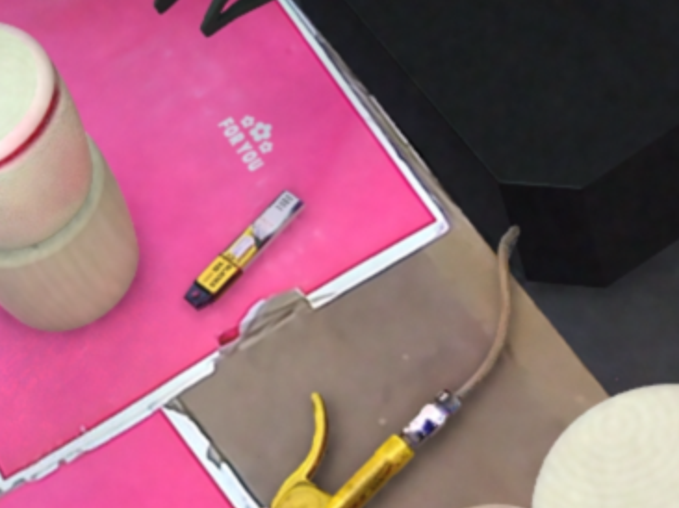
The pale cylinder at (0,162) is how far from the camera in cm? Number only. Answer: 169
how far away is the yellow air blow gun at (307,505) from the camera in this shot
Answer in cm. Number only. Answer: 176
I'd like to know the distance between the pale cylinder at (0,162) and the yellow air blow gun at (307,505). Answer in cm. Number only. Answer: 35
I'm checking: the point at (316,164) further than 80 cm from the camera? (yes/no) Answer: yes
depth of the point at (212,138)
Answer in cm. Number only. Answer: 198
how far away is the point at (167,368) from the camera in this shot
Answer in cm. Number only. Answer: 187
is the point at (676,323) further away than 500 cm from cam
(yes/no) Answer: no
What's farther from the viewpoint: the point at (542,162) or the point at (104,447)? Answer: point at (542,162)
